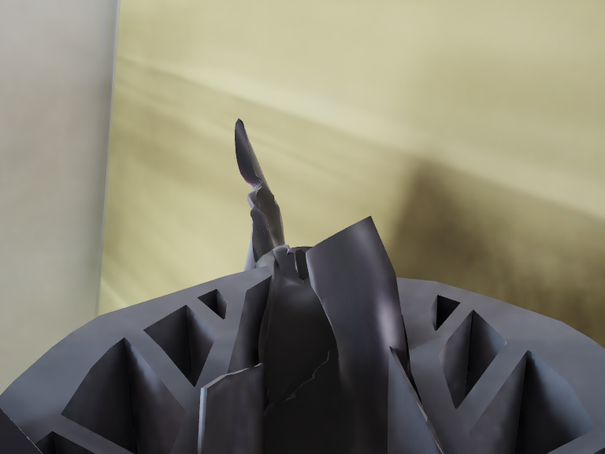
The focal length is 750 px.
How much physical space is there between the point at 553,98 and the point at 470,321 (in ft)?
0.375

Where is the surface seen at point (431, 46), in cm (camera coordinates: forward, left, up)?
(23.2, -4.0, 5.6)

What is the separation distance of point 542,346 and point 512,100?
13.4 cm

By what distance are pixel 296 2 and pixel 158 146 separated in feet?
0.480

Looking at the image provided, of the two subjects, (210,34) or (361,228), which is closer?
(361,228)

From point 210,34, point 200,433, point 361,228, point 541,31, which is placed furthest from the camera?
point 210,34

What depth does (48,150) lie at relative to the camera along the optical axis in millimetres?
460

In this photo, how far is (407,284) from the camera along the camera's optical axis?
0.370 feet

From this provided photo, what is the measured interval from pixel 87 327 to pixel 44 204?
402 mm

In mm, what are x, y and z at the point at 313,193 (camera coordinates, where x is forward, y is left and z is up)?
(288, -4, 13)

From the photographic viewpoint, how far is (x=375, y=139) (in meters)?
0.256

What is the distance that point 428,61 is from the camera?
9.17 inches

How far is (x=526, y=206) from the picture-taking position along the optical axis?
0.665ft

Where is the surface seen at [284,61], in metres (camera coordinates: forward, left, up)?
(0.302, 0.007, 0.067)

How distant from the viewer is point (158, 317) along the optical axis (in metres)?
0.094

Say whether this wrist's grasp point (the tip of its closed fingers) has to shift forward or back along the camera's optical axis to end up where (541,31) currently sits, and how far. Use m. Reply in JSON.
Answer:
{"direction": "forward", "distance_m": 0.073}

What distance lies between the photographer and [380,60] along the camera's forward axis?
0.252m

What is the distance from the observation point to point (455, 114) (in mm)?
224

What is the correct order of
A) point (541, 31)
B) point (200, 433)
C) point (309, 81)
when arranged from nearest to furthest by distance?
point (200, 433) → point (541, 31) → point (309, 81)

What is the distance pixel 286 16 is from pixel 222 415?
252mm

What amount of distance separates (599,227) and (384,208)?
0.082 meters

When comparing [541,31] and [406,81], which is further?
[406,81]

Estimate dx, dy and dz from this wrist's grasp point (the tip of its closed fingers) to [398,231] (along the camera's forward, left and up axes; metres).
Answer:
(0.123, -0.028, 0.014)

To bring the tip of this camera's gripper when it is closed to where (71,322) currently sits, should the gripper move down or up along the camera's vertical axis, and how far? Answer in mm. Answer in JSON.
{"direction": "down", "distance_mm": 50}

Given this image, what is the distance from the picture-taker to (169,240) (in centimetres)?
40.2

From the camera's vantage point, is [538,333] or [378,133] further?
[378,133]

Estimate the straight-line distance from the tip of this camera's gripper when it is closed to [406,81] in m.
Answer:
0.136
